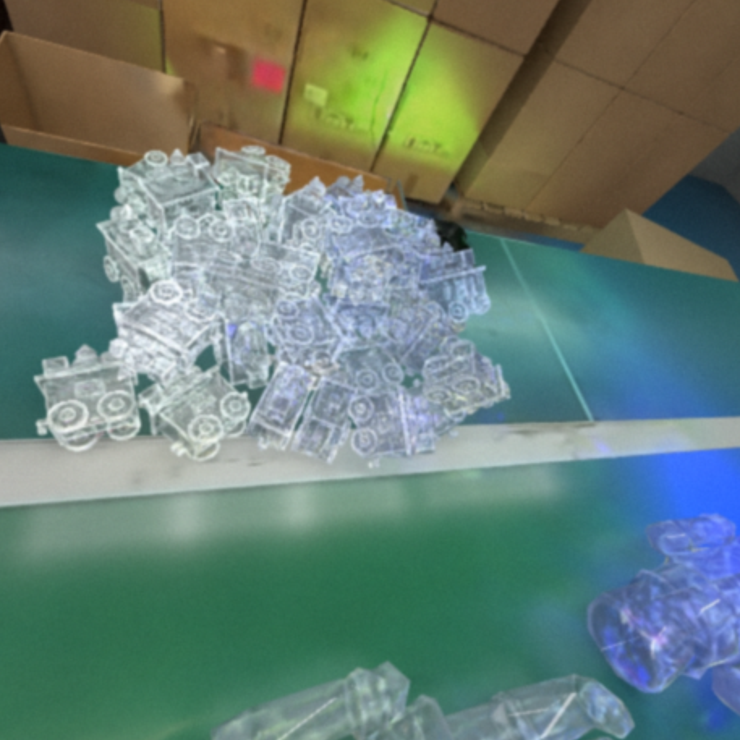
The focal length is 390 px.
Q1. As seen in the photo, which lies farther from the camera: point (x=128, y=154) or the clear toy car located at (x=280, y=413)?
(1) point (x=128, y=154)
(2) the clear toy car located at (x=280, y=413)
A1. 1

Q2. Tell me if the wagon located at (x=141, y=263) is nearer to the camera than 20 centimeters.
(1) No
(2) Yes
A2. 1

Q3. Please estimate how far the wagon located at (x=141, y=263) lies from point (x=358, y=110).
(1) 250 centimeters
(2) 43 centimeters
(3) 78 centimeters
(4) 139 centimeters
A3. 4

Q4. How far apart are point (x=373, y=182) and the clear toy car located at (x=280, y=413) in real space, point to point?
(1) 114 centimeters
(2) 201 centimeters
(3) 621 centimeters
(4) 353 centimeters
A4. 1

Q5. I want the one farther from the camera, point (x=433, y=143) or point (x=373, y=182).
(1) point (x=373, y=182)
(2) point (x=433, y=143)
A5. 2

